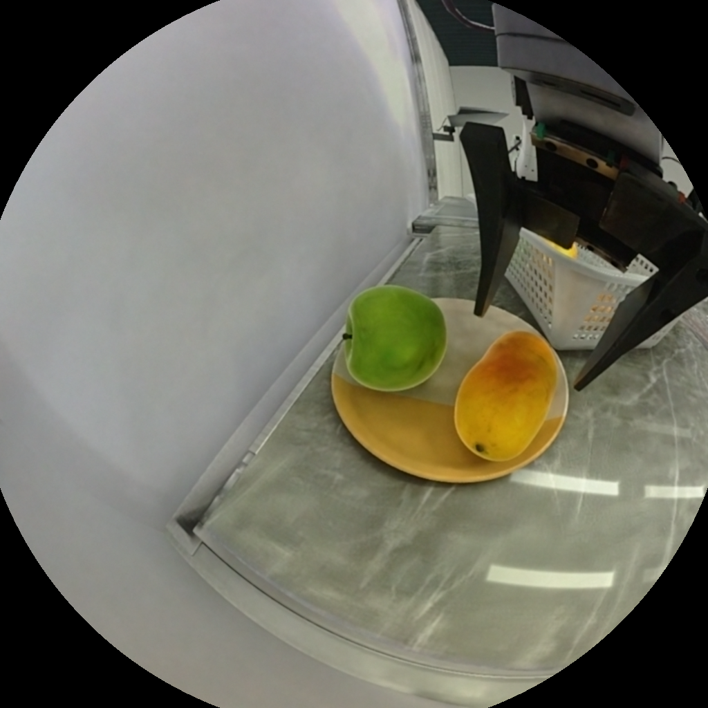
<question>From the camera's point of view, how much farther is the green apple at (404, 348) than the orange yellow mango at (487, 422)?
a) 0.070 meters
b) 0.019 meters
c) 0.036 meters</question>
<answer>c</answer>
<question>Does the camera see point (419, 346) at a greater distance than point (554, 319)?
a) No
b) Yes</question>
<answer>a</answer>
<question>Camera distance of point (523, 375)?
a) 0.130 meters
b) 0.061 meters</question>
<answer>a</answer>
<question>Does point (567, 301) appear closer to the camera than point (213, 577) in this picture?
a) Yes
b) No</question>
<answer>b</answer>
